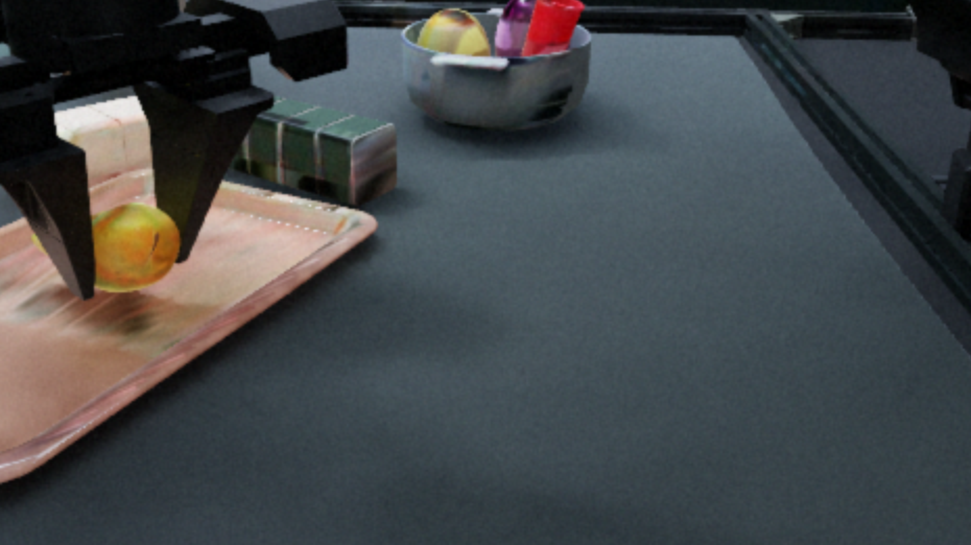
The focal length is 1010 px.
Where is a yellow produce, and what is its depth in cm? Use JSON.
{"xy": [143, 257], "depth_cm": 37.1}
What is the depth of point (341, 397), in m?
0.356
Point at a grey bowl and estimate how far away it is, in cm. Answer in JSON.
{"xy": [539, 92], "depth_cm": 59.4}
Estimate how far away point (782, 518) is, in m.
0.302
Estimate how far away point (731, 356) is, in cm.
38.6
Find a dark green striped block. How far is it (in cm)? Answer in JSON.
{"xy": [366, 163], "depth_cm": 50.8}
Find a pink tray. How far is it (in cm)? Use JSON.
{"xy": [30, 376], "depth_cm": 36.2}
